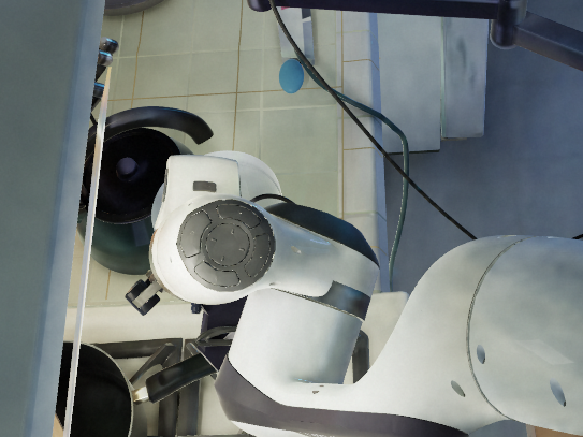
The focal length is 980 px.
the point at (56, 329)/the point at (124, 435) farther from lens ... the point at (124, 435)
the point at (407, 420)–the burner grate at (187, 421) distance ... 0.60 metres
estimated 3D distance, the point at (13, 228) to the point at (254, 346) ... 0.26 metres
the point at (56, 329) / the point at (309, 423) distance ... 0.22 metres
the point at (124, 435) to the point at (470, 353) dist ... 0.69 metres
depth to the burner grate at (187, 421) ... 1.16 metres
